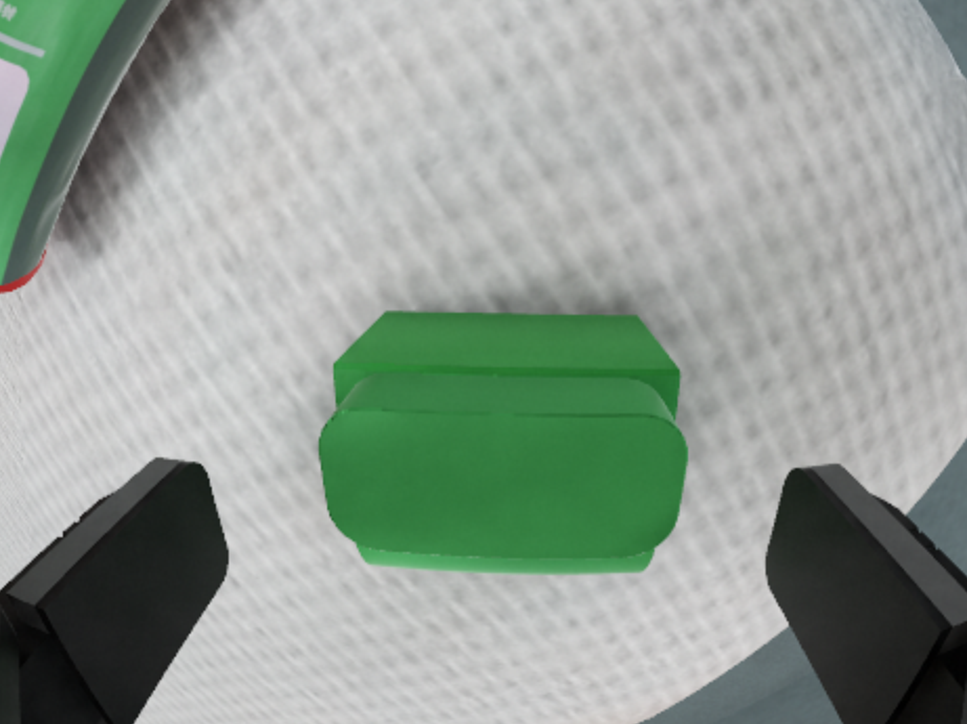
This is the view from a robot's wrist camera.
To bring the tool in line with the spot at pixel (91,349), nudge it left.
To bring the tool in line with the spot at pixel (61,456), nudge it left.
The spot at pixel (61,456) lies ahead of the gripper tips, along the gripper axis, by 60 mm.
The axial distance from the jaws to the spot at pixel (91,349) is 59 mm.
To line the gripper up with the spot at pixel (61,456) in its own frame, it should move 158 mm left and 38 mm down.
